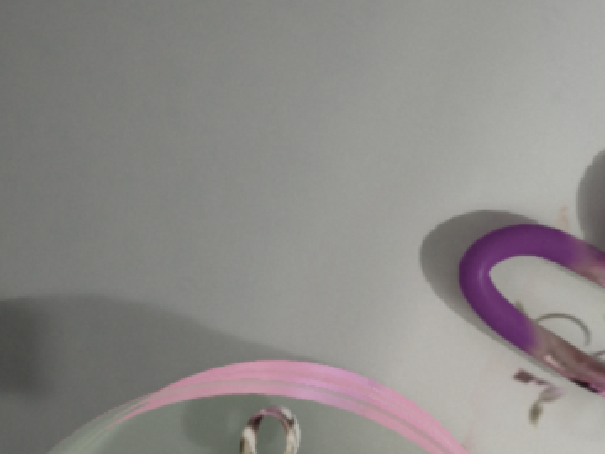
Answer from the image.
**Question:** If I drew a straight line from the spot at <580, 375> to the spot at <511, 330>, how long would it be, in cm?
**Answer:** About 2.5 cm, straight-line.

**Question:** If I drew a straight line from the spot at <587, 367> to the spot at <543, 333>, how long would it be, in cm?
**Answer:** About 1.7 cm, straight-line.

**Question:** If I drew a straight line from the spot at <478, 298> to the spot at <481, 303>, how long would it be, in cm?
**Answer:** About 0.2 cm, straight-line.

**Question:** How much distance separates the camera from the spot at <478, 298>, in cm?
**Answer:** About 22.3 cm.

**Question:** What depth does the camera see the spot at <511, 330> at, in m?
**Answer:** 0.223 m or so.

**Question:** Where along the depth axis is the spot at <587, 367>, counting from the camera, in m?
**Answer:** Around 0.222 m.

